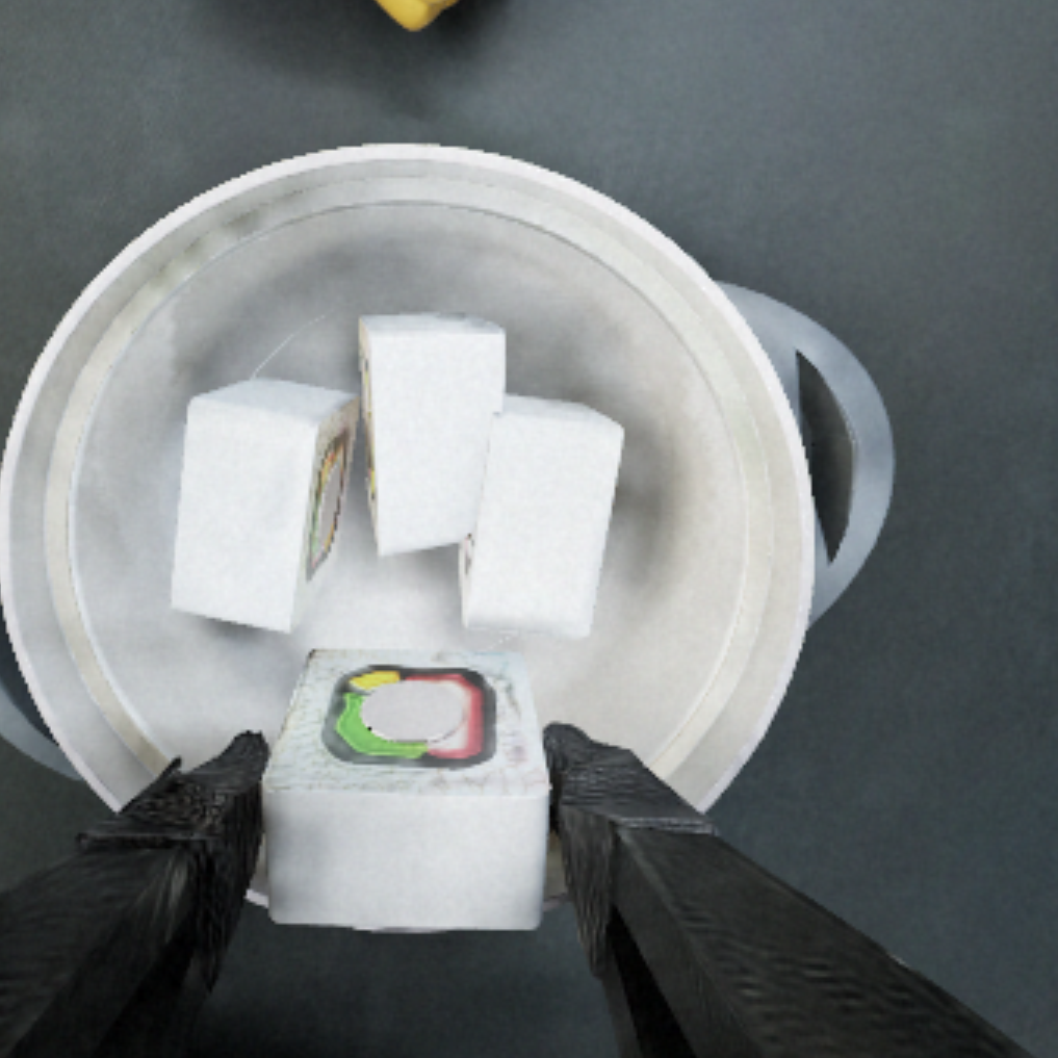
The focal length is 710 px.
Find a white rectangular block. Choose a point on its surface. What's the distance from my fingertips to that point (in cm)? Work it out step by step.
Where the fingertips would meet: at (410, 748), depth ≈ 11.2 cm
White rectangular block: at (429, 769), depth ≈ 9.7 cm
Ahead = object depth − fingertip depth = 9.7 − 11.2 = -1.5 cm
Right of the fingertips ≈ 0.3 cm
Down from the fingertips ≈ -0.3 cm
Distance = √(ahead² + right² + down²) = √((-1.5)² + 0.3² + (-0.3)²) = 1.6 cm
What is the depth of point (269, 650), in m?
0.160
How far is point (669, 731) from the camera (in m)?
0.118
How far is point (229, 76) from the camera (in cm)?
14.3
